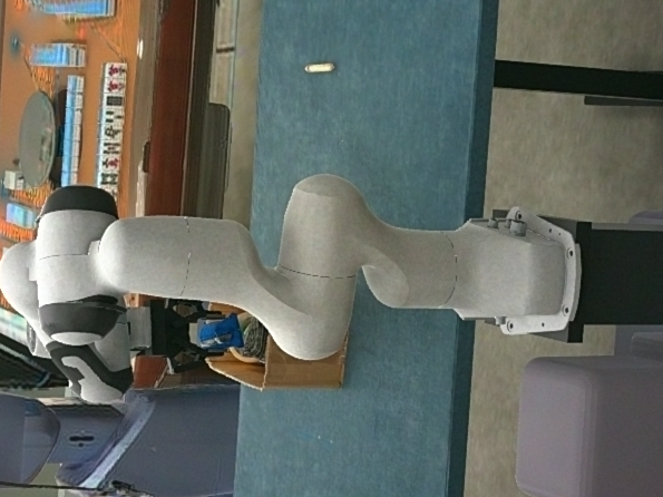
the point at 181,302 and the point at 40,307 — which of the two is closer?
the point at 40,307

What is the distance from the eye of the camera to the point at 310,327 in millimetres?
2500

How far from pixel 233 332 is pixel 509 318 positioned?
567 mm

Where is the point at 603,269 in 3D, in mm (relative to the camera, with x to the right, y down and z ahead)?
(396, 30, 2700)

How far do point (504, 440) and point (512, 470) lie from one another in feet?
0.23

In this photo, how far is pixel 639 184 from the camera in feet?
12.04

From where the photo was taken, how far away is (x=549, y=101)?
392.9cm

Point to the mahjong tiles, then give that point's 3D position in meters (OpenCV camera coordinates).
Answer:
(114, 145), at (-0.470, -0.223, 4.001)

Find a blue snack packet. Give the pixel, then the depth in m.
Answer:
(231, 332), 3.075 m

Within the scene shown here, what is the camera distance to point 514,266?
2.58m

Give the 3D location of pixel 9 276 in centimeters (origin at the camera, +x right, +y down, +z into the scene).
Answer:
(-44.3, 3.9, 254.9)

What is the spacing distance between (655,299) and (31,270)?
919 mm

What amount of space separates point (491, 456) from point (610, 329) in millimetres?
500

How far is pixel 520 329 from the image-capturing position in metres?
2.68

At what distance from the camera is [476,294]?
2.60m

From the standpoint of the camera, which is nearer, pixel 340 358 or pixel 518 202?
pixel 340 358

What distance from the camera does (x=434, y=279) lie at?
2.57 metres

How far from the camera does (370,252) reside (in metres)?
2.51

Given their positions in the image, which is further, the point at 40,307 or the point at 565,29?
the point at 565,29
